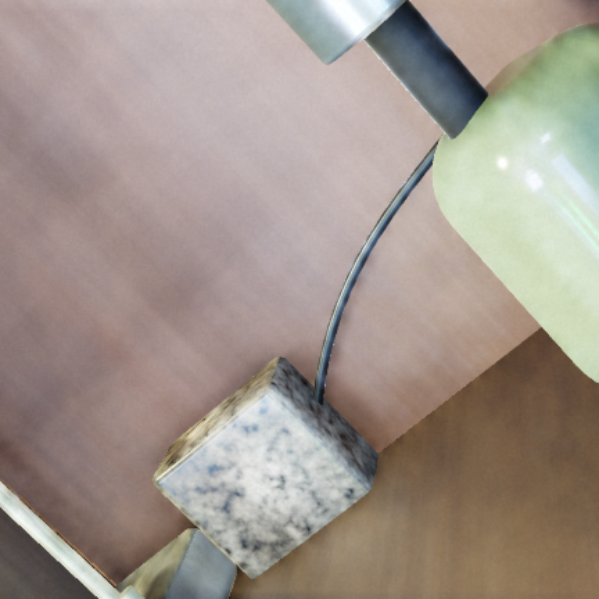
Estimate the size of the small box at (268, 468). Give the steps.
Real size ≈ 7.2 cm
Edges: (198, 527), (337, 411)
Apparent size = √((337 - 198)² + (527 - 411)²) = 181 px
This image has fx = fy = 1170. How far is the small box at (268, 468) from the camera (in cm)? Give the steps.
Distance from the camera = focal length · real size / apparent size = 1170 · 7.2 / 181 = 46.5 cm
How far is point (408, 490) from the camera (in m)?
0.432
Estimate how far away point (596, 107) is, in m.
0.292
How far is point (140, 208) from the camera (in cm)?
46.0
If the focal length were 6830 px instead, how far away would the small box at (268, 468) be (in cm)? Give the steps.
Distance from the camera = focal length · real size / apparent size = 6830 · 7.2 / 181 = 271.7 cm
